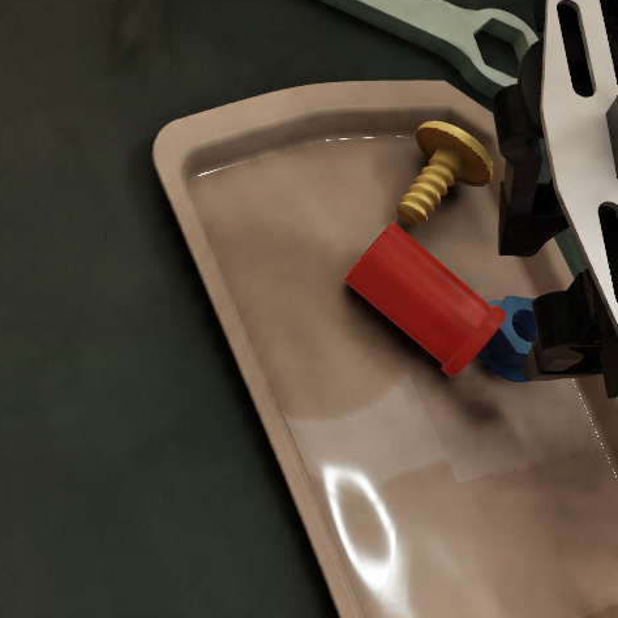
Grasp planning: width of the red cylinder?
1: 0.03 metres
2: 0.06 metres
1
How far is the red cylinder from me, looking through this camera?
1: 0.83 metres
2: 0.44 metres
1
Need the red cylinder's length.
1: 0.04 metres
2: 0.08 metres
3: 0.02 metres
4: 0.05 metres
4
